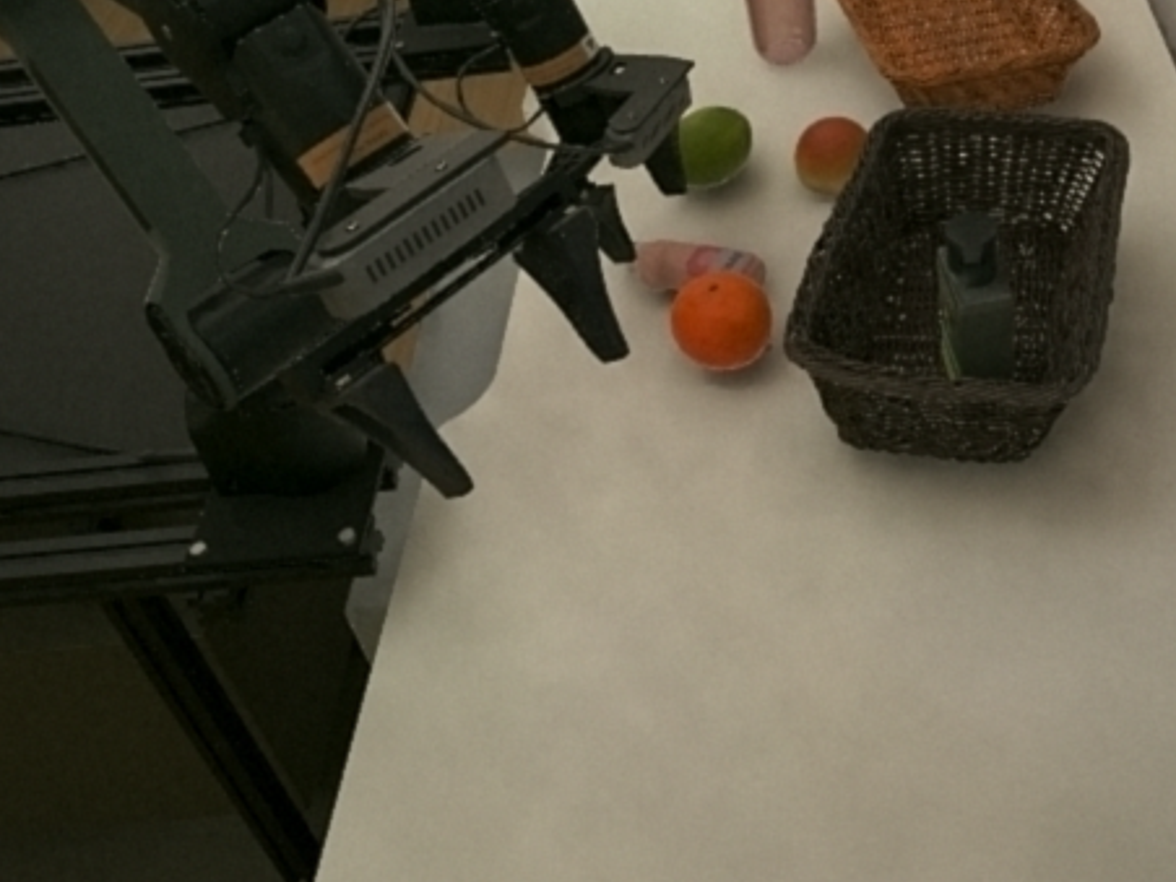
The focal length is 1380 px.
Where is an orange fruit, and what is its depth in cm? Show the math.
Pixel: (716, 313)
Edge pixels: (668, 320), (772, 320)
Apparent size = 772 - 668 = 104 px
True size ~ 7.4 cm
Distance from the camera = focal length * true size / apparent size = 1380 * 7.4 / 104 = 98.2 cm
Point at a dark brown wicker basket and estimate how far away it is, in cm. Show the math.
Pixel: (823, 310)
Edge pixels: (806, 259), (1110, 304)
Apparent size = sqrt((1110 - 806)**2 + (304 - 259)**2) = 307 px
True size ~ 19.7 cm
Distance from the camera = focal length * true size / apparent size = 1380 * 19.7 / 307 = 88.6 cm
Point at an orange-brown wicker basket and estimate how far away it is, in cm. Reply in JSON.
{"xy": [987, 87], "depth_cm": 117.4}
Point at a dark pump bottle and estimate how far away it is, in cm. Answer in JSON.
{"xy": [961, 290], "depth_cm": 85.2}
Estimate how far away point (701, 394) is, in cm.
98.9
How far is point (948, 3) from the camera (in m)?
1.34
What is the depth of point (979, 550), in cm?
85.0
